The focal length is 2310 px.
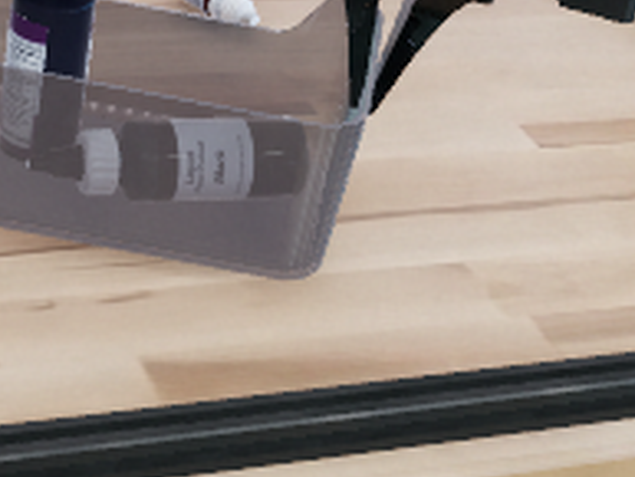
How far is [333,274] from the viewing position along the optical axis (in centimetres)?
97.4

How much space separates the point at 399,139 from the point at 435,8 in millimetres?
162

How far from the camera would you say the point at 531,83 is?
1.161 m

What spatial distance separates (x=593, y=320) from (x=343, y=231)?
0.116 meters

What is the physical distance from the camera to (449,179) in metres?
1.062

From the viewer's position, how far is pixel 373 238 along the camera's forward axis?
3.298 feet

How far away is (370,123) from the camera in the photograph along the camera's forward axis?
3.598 feet

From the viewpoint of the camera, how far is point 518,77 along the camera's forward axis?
1.165 metres

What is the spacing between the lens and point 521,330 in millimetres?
960

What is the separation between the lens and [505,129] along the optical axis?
3.651 ft

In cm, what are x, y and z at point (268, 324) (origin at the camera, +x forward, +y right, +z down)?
(93.4, -2.0, 3.5)

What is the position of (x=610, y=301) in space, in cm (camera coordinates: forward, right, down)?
(99.2, 12.6, 2.7)

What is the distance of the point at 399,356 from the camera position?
92.9 centimetres

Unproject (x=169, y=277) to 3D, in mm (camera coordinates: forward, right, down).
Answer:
(952, -61, 16)
